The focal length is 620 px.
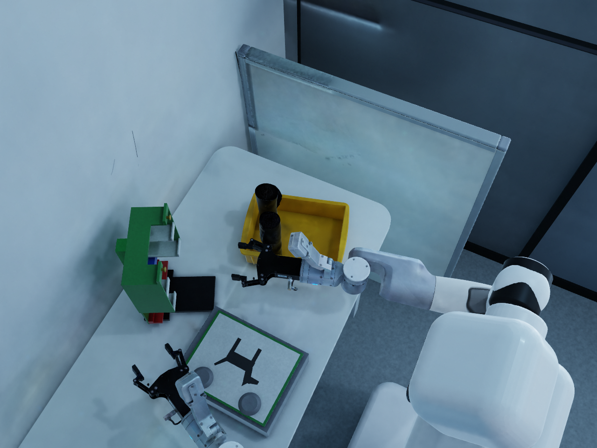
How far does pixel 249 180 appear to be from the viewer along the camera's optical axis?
1.665 m

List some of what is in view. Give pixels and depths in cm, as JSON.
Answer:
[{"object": "green rack", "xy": [152, 227], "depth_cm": 137.1}, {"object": "slab", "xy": [297, 372], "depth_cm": 135.3}, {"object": "black garbage bag roll", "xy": [273, 198], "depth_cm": 144.5}, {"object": "grey rectangular block", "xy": [234, 361], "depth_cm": 136.2}]

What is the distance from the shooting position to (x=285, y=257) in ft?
4.505

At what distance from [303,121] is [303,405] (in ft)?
2.491

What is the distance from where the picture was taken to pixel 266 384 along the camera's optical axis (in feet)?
4.386

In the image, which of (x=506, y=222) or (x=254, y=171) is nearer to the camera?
(x=254, y=171)

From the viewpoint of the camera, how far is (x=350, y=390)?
83.65 inches

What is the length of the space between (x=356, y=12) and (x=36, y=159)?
3.257 feet

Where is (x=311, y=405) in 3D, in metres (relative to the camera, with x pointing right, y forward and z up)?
(0.044, 2.101, -0.618)

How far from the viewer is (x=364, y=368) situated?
7.092ft

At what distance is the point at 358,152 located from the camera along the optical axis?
170.0cm

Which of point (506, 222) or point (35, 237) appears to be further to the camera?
point (506, 222)

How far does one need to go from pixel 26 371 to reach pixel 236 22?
3.089 feet

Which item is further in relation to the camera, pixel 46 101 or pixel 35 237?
pixel 35 237

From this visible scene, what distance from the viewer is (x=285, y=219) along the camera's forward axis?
160.0 cm

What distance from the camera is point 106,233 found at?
1.346 m

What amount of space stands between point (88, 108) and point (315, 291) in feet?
2.252

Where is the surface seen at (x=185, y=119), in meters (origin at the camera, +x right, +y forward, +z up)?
(-0.272, 1.483, 0.252)
